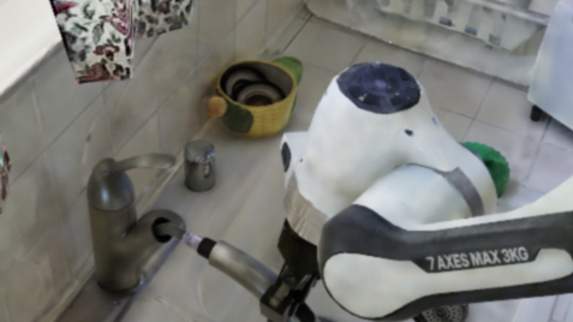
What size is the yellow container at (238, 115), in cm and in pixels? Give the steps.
Actual size ~ 11.8 cm
Opposite edges: (215, 96), (296, 96)
Size in pixels = 296 - 215 = 81 px
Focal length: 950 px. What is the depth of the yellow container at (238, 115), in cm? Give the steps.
Distance from the camera = focal length * actual size / size in pixels = 950 * 11.8 / 81 = 138.4 cm
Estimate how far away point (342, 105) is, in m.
0.769
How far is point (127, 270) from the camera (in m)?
1.133
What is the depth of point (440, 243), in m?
0.687
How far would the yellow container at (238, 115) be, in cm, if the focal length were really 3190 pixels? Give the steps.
Distance from the camera = focal length * actual size / size in pixels = 3190 * 11.8 / 81 = 464.7 cm
